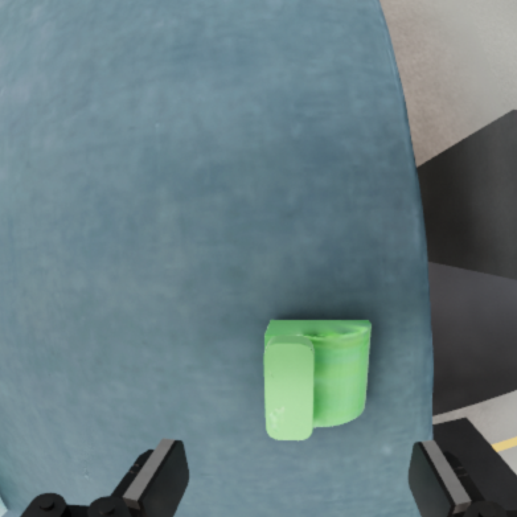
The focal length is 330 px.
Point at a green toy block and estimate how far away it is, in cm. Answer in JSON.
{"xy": [328, 365], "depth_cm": 18.6}
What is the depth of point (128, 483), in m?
0.079
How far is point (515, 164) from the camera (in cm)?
22.2
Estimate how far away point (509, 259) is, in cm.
24.9
